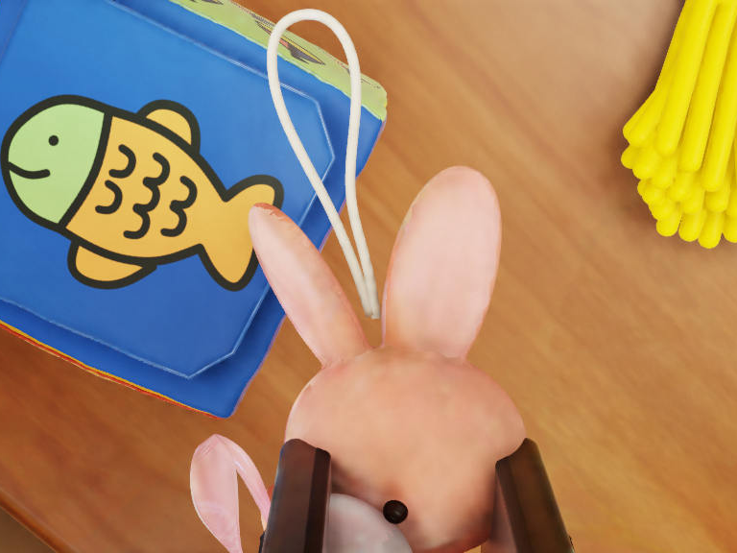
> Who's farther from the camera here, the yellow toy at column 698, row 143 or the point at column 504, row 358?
the point at column 504, row 358
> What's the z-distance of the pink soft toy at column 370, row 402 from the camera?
4.6 in
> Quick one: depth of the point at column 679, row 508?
11.5 in
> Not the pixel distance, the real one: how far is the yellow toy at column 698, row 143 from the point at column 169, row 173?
5.5 in
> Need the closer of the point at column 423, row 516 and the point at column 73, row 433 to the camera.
the point at column 423, row 516
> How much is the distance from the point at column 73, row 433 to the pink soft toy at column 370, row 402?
7.5 in
